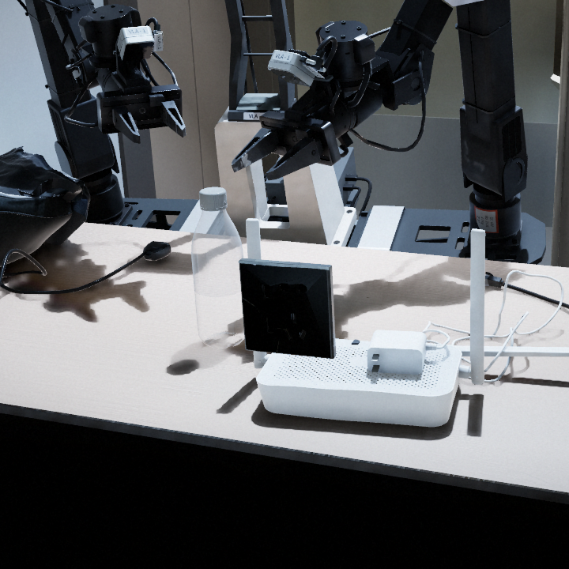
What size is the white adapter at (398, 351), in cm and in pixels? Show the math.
Physical size ≈ 6.0 cm
Opposite edges: (367, 350), (425, 353)
Size in pixels = √((425 - 367)² + (353 - 350)²) = 58 px
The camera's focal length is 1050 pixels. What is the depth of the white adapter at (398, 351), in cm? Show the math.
Depth = focal length × physical size / size in pixels = 1050 × 6.0 / 58 = 108.6 cm
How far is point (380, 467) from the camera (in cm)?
95.7
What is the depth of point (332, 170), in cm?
165.0
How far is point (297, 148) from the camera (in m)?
1.189
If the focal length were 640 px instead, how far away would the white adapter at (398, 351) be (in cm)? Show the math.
Depth = focal length × physical size / size in pixels = 640 × 6.0 / 58 = 66.2 cm
